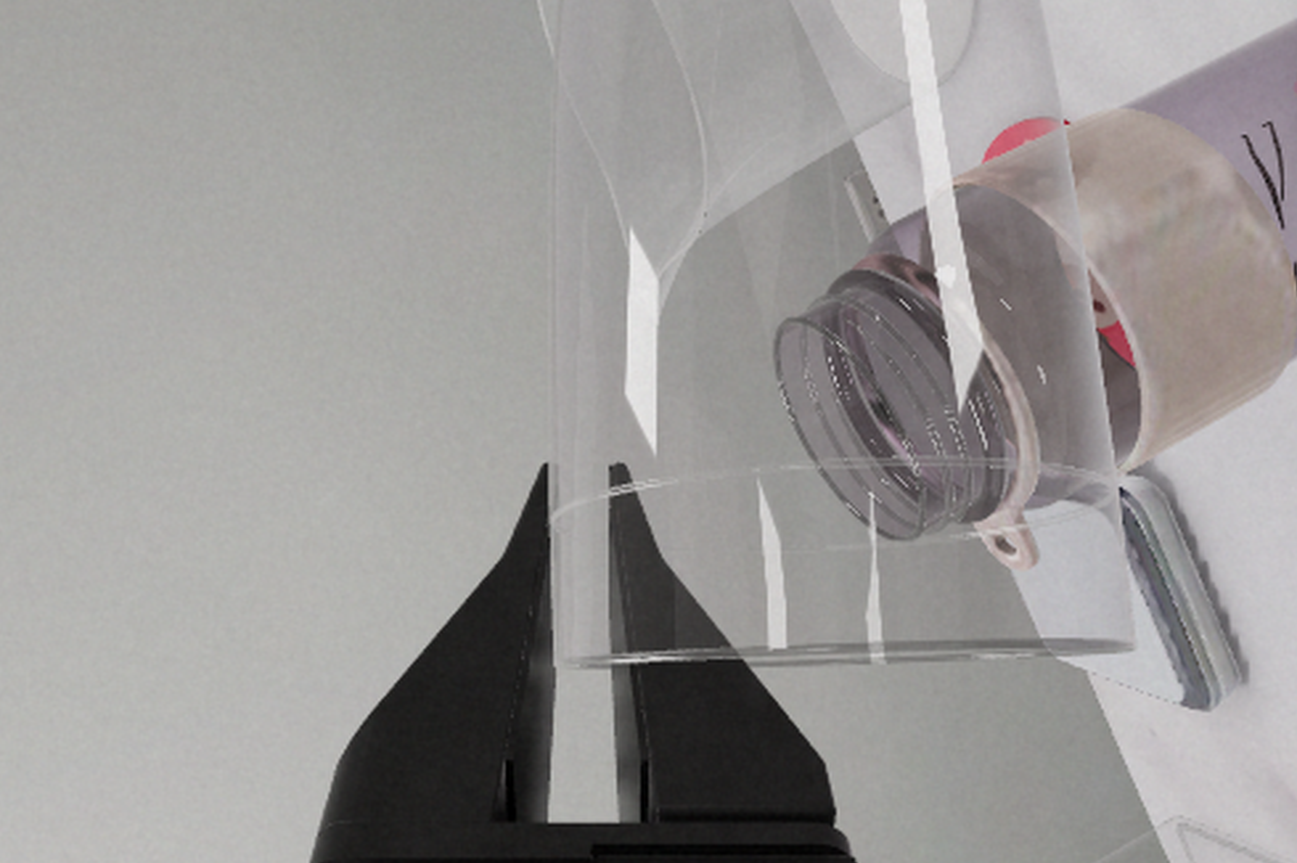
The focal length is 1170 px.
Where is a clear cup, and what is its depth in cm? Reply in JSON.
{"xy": [880, 448], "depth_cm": 14.3}
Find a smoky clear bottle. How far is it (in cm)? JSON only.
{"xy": [1248, 181], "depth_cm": 26.2}
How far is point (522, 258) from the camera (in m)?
1.299
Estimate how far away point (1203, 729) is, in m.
0.580
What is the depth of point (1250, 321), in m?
0.259
